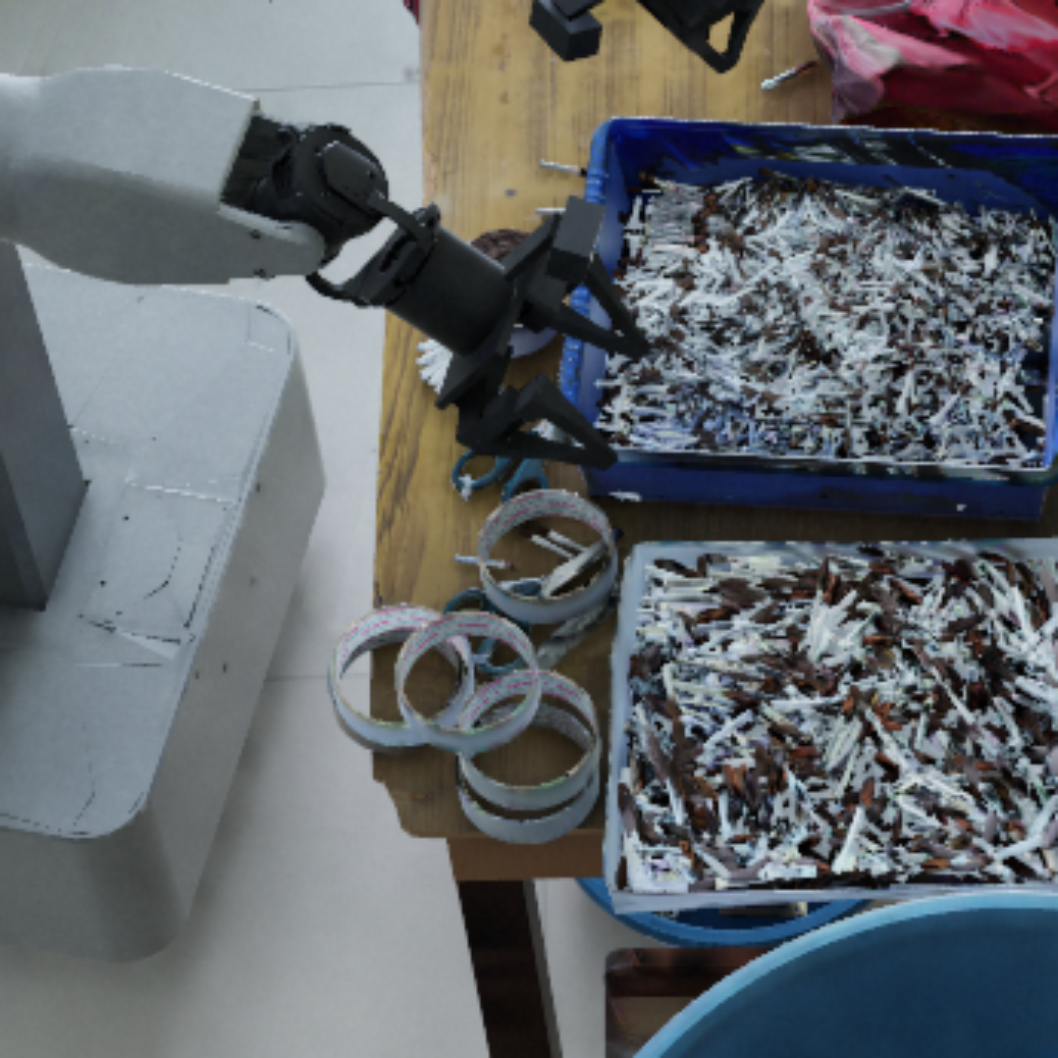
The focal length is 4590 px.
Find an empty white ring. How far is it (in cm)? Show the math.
Location: (509, 603)
Edge pixels: (477, 556), (617, 556)
Apparent size = 617 - 477 = 140 px
Actual size: about 9.0 cm
Depth = focal length * actual size / apparent size = 4590 * 9.0 / 140 = 295.1 cm
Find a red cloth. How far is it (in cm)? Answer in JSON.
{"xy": [958, 13], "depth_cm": 293.3}
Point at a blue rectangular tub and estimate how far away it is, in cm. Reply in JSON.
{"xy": [876, 487], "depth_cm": 279.5}
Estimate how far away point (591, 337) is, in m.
2.689
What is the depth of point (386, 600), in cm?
280.0
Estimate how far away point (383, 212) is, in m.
2.552
